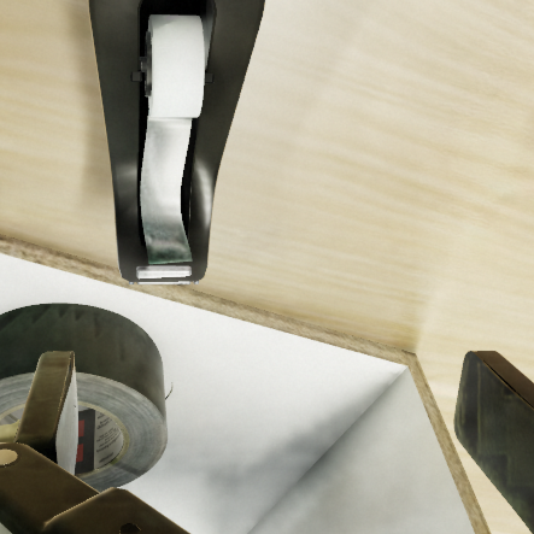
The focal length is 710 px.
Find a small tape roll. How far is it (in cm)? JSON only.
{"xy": [183, 71], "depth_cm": 26.9}
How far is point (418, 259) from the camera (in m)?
0.431
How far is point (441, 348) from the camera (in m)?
0.488
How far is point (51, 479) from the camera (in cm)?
10.2
